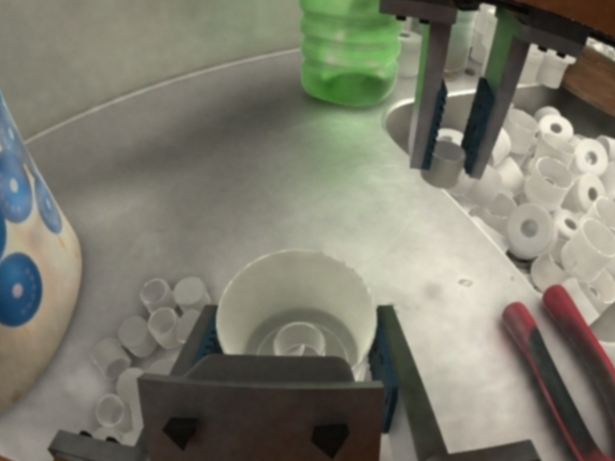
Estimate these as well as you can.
The fingertips would draw level with the white cap seen at (537, 215) after a forward move of 8 inches.
For alignment with the white cap seen at (537, 215), the direction of travel is right.
